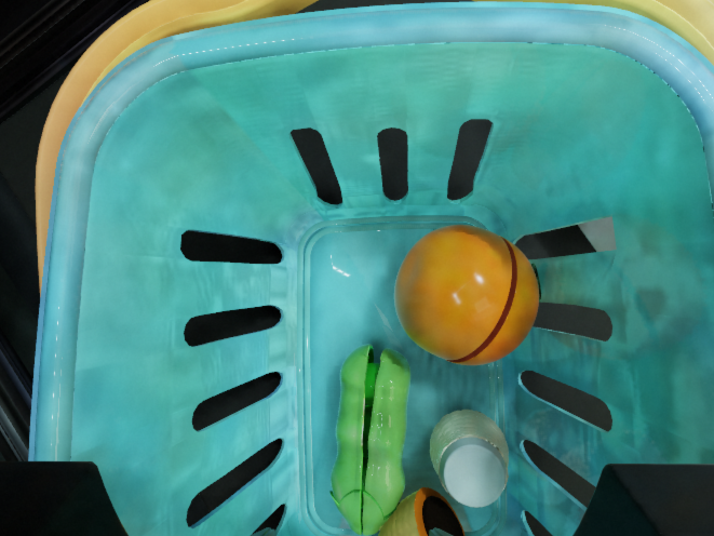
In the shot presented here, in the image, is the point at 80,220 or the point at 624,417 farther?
the point at 624,417

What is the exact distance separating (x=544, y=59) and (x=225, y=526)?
20.0 cm

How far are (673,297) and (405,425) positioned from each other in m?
0.13

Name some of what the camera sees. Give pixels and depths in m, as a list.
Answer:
- orange ball [462,295]: 0.178 m

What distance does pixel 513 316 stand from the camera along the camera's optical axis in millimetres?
182

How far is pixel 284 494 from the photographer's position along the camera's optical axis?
0.780 ft

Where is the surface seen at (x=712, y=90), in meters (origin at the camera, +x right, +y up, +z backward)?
(0.084, 0.042, -0.108)

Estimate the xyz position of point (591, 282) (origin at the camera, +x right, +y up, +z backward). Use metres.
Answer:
(0.083, -0.005, -0.166)

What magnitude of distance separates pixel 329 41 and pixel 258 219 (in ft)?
0.36

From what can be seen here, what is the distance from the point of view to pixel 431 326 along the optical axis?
0.19m

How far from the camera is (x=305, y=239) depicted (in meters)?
0.25

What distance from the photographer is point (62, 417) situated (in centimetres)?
12.3

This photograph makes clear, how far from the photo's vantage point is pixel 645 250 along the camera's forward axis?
136mm

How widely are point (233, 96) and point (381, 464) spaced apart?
16.8 cm

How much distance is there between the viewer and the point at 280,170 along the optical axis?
19.3cm

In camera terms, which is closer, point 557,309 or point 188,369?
point 188,369

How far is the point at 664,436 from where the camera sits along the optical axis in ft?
0.44

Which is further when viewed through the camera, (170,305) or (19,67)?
(19,67)
